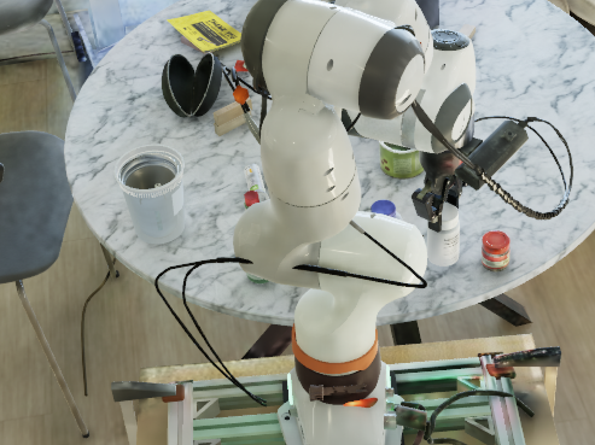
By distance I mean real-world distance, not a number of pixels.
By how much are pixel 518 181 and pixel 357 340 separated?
647mm

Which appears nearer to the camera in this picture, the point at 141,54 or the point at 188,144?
the point at 188,144

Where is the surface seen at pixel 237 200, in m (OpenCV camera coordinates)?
(-0.105, -0.038, 2.403)

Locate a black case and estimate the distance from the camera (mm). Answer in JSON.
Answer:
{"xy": [203, 83], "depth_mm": 2650}

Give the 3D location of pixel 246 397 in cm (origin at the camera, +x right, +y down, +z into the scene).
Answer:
(-7.6, 26.3, 207.8)

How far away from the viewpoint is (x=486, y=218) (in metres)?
2.325

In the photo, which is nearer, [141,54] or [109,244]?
[109,244]

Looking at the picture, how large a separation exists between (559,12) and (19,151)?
1184mm

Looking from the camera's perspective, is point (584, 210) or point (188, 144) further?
point (188, 144)

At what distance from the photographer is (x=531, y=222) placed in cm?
231.1

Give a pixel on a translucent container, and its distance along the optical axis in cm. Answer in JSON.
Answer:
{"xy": [149, 208], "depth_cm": 226.8}

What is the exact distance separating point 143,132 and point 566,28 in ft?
2.797

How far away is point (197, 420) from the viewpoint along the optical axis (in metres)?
2.044

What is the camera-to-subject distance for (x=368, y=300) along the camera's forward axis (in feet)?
5.846

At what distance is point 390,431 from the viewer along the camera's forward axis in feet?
6.539

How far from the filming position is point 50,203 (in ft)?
9.471

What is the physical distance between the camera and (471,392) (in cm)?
202.5

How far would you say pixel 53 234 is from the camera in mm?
2821

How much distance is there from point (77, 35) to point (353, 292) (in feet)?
7.442
